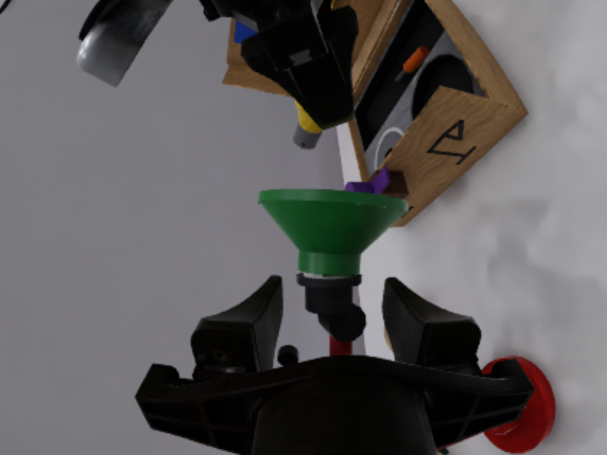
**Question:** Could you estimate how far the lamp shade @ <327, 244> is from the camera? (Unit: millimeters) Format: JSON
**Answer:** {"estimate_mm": 150}

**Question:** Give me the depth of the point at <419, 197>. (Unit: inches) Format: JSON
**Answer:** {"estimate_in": 12.7}

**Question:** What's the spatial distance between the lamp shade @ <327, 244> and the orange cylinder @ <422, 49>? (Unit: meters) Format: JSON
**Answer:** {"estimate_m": 0.266}

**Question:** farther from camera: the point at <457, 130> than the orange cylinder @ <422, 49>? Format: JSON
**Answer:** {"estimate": false}

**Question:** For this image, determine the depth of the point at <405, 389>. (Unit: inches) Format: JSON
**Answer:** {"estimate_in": 3.5}

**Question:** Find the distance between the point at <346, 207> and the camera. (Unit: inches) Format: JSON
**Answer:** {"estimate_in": 5.3}

